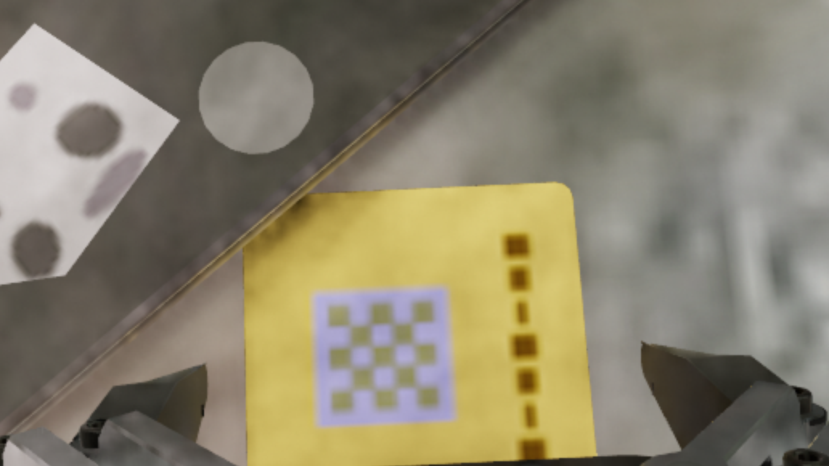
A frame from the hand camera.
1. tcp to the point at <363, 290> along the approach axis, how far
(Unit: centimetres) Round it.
roughly 1 centimeter
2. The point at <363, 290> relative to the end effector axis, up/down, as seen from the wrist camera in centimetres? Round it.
up: 1 centimeter
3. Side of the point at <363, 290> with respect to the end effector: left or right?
left
